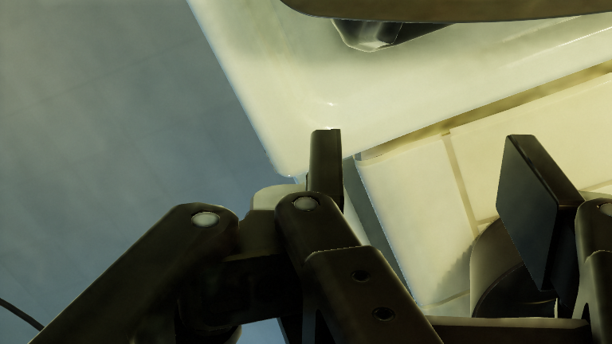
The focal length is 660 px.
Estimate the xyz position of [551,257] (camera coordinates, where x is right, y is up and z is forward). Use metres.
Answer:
(0.050, -0.018, 0.135)

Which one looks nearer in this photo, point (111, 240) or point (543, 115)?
point (543, 115)

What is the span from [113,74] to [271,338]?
824 mm

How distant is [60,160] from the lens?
4.582 ft

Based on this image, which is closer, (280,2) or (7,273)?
(280,2)

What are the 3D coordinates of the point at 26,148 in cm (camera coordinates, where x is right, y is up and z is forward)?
(-58.2, 4.9, 137.7)

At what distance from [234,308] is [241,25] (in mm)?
158

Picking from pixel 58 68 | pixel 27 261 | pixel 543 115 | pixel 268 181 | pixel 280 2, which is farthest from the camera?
pixel 27 261

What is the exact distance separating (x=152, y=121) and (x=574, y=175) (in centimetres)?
112.9

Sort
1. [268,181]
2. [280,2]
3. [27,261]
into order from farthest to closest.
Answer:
[27,261], [268,181], [280,2]

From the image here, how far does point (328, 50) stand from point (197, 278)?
175mm

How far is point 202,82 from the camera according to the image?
1.30 meters

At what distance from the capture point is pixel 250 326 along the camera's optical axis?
1.71m

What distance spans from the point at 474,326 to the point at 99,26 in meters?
1.24

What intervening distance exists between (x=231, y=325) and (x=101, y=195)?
139.9cm

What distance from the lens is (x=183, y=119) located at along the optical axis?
134.6 cm

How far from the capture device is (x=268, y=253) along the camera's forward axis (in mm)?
119

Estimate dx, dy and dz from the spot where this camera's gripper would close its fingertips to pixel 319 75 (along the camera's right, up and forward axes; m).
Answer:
(-0.023, 0.039, 0.111)

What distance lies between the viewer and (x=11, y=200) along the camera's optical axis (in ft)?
4.77

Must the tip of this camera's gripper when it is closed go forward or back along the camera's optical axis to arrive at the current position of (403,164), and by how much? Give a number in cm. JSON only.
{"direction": "forward", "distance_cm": 13.6}

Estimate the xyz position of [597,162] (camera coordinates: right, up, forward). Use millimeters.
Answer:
(136, 4, 309)

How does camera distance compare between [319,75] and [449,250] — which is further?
[449,250]

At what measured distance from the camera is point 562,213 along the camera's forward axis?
0.13 m

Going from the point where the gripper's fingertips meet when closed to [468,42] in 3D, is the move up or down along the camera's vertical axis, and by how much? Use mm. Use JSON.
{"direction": "up", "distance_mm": 51}

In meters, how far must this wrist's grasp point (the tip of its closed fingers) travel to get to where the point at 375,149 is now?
0.14

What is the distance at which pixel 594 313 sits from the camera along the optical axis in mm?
94

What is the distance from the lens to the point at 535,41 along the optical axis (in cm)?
27.2
